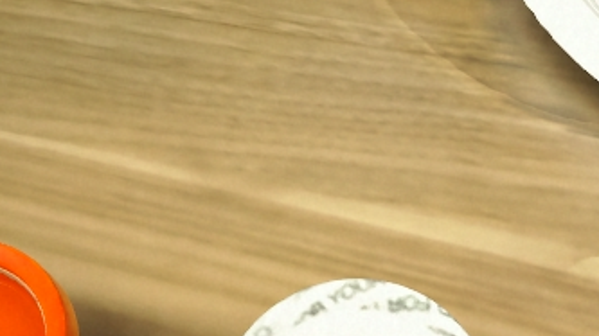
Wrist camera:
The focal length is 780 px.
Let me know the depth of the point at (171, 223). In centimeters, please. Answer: 22.5 centimeters.
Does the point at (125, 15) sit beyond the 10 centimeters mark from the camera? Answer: Yes.
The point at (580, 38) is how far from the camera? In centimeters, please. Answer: 22.1 centimeters.
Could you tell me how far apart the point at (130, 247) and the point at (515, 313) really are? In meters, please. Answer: 0.107 meters.
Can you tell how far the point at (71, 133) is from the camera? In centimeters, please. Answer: 24.6 centimeters.
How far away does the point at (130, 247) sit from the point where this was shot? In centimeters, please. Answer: 22.2 centimeters.
